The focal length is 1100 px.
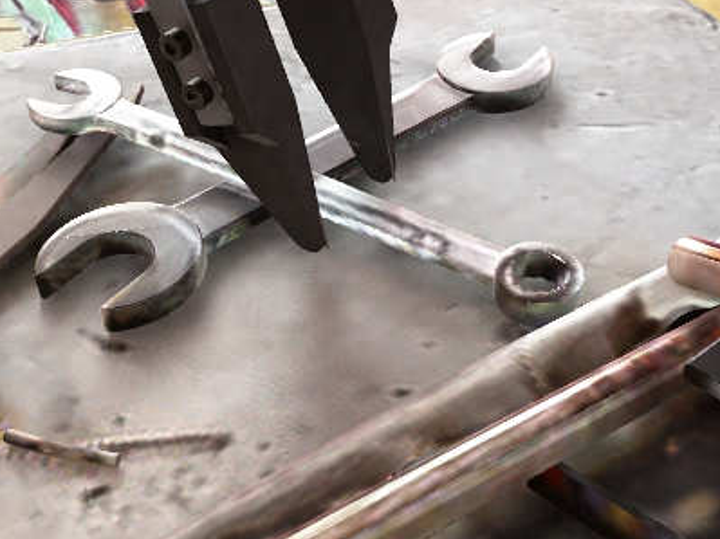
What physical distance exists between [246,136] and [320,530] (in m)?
0.10

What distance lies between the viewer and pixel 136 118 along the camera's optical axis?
0.860ft

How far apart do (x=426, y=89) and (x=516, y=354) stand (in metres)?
0.14

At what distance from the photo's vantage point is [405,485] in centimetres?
12.4

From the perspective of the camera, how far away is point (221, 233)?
0.24 meters

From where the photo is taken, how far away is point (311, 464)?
0.455 ft

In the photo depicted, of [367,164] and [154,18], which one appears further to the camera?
[367,164]

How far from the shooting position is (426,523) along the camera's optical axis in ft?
0.41

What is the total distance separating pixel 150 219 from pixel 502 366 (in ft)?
0.37

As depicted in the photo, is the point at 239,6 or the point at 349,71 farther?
the point at 349,71

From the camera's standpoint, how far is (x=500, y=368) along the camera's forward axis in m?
0.15

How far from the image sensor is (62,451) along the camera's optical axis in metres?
0.20

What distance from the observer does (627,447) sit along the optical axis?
15.4 cm

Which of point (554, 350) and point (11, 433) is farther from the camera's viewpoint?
point (11, 433)

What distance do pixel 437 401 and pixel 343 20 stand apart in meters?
0.11

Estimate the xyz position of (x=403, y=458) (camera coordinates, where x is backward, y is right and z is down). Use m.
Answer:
(-0.138, 0.005, 0.024)

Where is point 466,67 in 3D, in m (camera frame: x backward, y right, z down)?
(-0.282, 0.027, -0.052)

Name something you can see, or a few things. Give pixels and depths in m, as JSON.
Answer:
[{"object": "scissors", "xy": [15, 197], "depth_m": 0.252}, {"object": "silver combination wrench", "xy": [336, 206], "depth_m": 0.237}, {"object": "open end wrench", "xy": [147, 224], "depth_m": 0.239}, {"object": "nail", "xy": [114, 458], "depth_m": 0.197}]
